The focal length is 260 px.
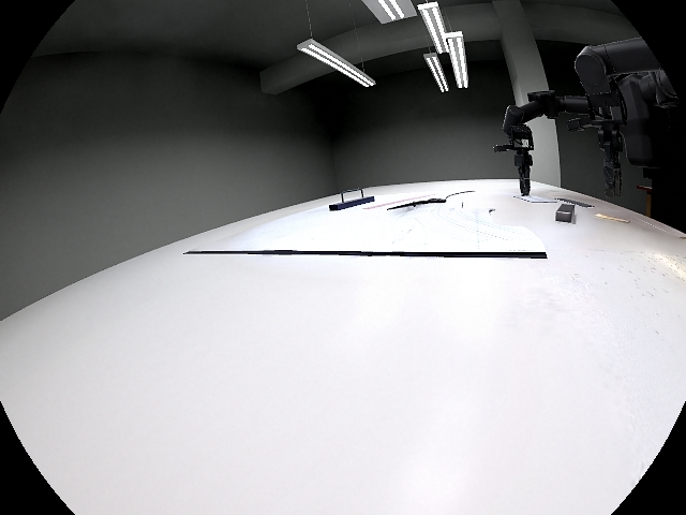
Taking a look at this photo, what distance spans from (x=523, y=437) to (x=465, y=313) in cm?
12.6

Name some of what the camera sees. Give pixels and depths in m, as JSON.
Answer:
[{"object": "long dark weight", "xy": [362, 200], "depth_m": 1.102}, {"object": "long thin black strip", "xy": [416, 255], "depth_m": 0.357}]

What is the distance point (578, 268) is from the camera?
0.219 m

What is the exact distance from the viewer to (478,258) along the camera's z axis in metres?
0.314

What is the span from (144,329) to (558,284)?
477mm

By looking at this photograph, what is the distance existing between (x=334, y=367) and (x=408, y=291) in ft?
0.415

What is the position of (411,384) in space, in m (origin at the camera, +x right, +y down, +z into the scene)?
(0.041, 0.077, 0.138)

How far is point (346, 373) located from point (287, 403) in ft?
0.143

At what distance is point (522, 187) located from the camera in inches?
32.86

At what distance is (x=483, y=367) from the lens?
0.135 meters

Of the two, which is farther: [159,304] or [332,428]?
[159,304]

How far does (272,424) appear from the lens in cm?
12.0

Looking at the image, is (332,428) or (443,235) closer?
(332,428)

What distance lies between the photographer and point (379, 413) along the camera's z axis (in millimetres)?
121

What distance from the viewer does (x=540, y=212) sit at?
531 mm

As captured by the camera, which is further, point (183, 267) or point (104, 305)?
point (183, 267)

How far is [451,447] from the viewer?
0.294 ft

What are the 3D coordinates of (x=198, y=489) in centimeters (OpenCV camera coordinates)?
(-7.0, 11.3, 7.3)
